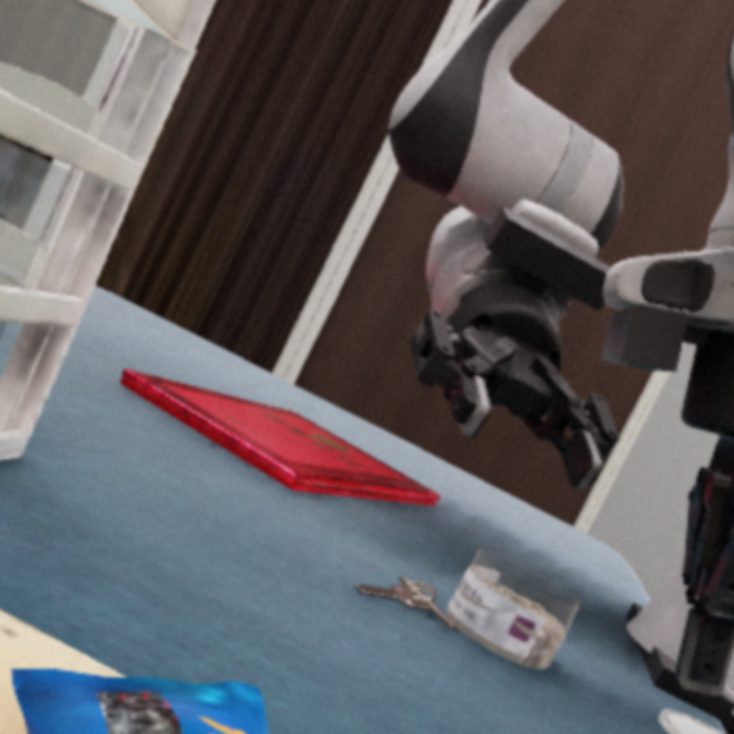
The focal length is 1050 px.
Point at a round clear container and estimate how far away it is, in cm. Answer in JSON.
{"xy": [527, 594], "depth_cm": 50.3}
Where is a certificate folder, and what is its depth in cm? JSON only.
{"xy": [263, 443], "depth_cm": 67.1}
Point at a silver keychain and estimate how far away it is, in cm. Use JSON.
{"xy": [414, 600], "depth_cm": 51.3}
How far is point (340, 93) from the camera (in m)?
1.441
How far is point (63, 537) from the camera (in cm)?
37.9
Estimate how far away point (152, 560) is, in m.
0.400
